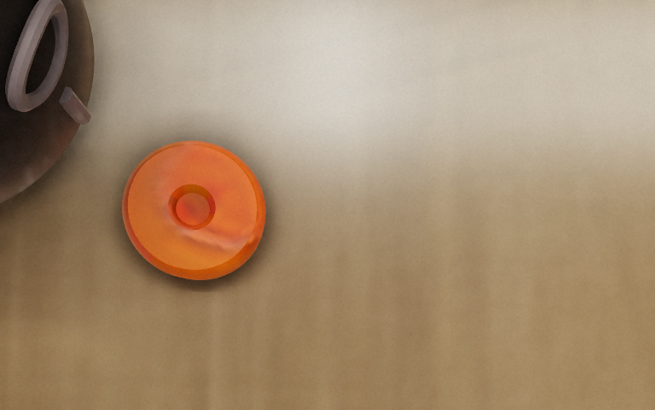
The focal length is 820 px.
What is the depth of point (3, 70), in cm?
16.5
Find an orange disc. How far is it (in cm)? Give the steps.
Position in the image: (201, 231)
Endpoints: (122, 210), (265, 210)
Size in pixels = 265 - 122 = 143 px
Physical size ≈ 3.9 cm
Depth = focal length * physical size / size in pixels = 820 * 3.9 / 143 = 22.4 cm
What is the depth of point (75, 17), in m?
0.197
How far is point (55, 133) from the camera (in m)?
0.204
